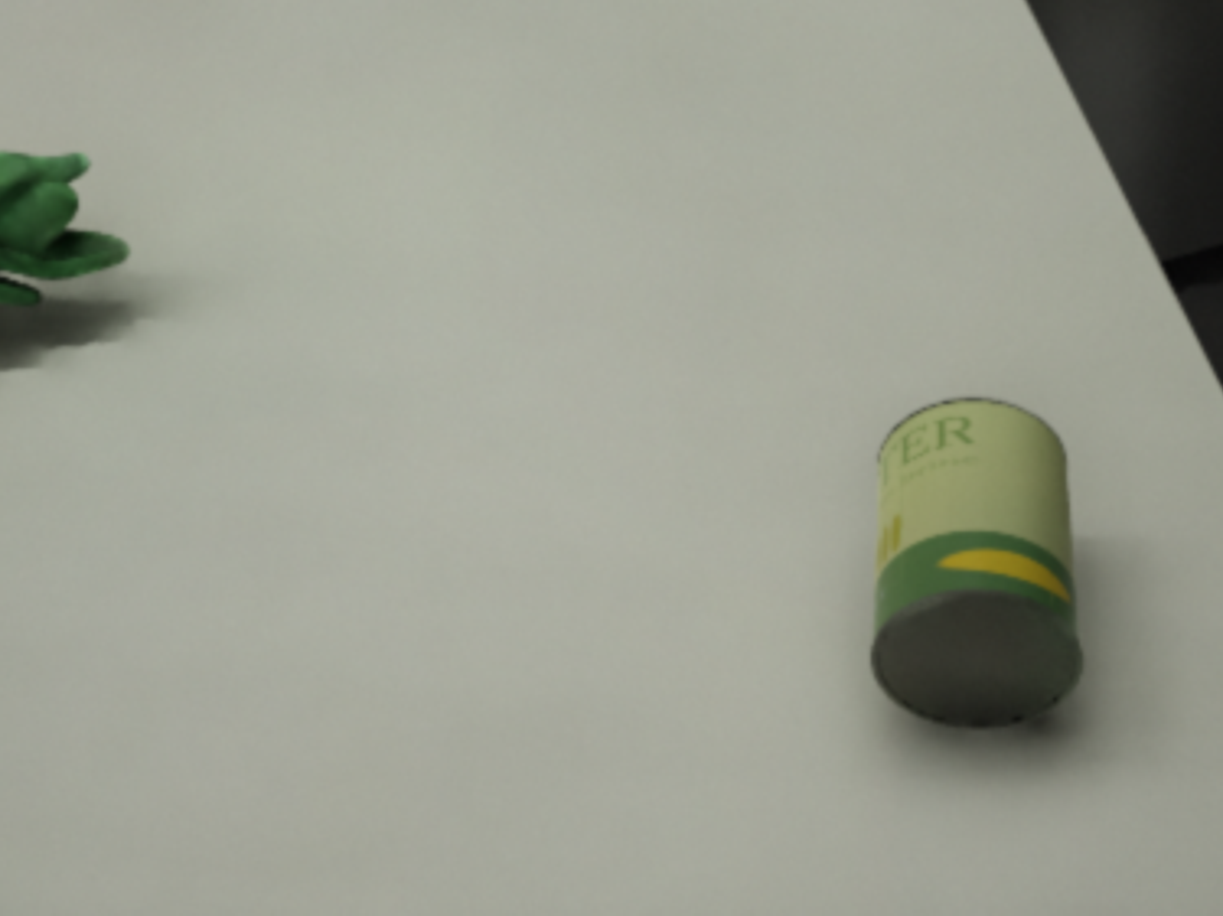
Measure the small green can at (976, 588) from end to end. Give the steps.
Real span ≈ 7.4 cm
Endpoints: (976, 398), (976, 730)
Span in the image = 730 - 398 = 332 px
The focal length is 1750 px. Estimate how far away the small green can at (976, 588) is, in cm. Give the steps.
Depth = focal length * real span / span in the image = 1750 * 7.4 / 332 = 39.0 cm
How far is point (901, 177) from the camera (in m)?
0.541
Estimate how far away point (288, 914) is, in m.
0.372
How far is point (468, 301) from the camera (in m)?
0.523
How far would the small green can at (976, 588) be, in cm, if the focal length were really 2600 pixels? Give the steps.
Depth = focal length * real span / span in the image = 2600 * 7.4 / 332 = 58.0 cm
